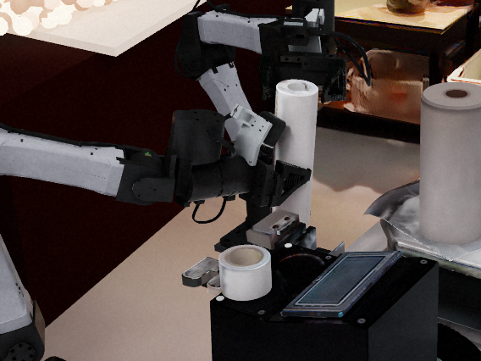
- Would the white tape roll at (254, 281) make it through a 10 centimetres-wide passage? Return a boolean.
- True
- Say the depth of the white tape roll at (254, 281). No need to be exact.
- It's about 115 centimetres away.
